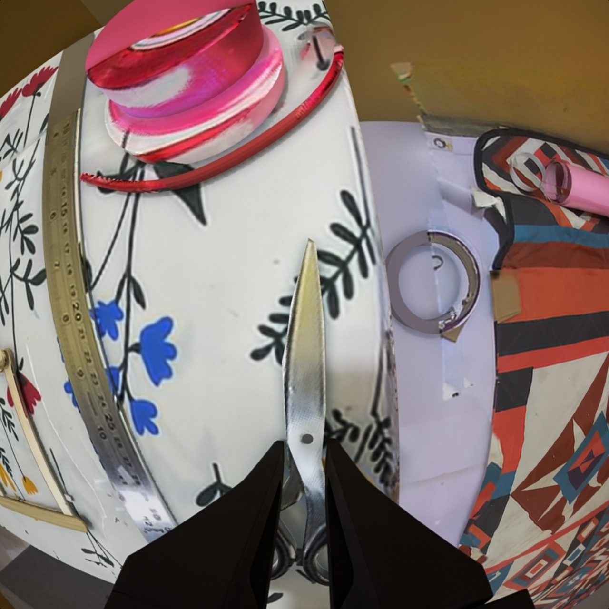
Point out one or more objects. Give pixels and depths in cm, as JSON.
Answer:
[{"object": "steel ruler", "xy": [99, 396], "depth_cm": 10.5}, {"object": "black handled scissors", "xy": [301, 395], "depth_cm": 9.9}, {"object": "wooden popsicle stick", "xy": [73, 522], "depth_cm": 10.6}, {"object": "tape roll", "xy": [469, 288], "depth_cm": 28.2}, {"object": "red ribbon roll", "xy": [161, 42], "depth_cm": 6.6}]

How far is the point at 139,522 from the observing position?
107 mm

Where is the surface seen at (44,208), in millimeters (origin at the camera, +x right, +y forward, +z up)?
(-132, 104, 49)

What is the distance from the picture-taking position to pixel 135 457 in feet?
0.346

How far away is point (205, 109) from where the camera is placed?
90mm

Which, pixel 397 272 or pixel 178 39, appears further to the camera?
pixel 397 272

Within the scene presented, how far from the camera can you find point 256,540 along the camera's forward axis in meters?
0.049

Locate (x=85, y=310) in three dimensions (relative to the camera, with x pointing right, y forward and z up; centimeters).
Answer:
(-9.5, 10.4, -0.3)

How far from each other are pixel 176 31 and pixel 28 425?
0.204 m

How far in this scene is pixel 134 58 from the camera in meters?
0.066

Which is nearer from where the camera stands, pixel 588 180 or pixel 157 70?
pixel 157 70

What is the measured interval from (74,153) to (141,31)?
7.0 cm

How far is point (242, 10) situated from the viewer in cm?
6.4

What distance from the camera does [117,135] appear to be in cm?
9.1

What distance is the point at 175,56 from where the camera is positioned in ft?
0.215

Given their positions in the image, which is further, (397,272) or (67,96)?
(397,272)

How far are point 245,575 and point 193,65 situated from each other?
13.5 centimetres

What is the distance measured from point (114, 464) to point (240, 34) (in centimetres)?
18.5
